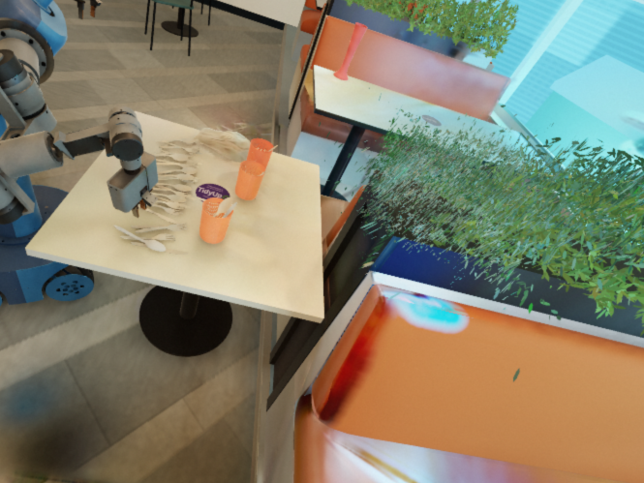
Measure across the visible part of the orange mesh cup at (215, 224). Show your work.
True size ≈ 13.6 cm
Opposite edges: (213, 243), (219, 198)
Apparent size = √((219 − 213)² + (243 − 198)²) = 45 px
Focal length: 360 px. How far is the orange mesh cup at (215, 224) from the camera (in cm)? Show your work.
Distance = focal length × true size / apparent size = 360 × 13.6 / 45 = 108.8 cm
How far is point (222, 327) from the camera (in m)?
1.742
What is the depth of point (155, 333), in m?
1.630
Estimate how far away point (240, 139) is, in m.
1.419
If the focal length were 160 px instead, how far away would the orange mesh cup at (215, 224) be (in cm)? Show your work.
Distance = focal length × true size / apparent size = 160 × 13.6 / 45 = 48.4 cm
